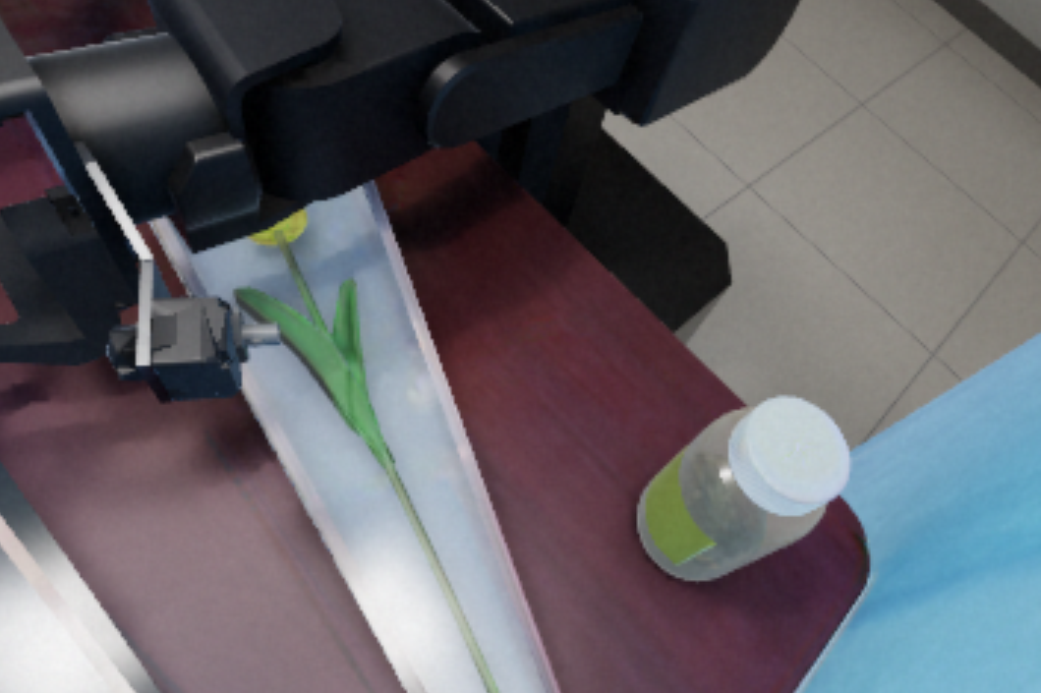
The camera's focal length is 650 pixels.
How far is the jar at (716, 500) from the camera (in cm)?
28.0
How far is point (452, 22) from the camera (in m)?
0.27
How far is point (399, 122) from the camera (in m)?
0.28
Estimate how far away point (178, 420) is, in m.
0.31
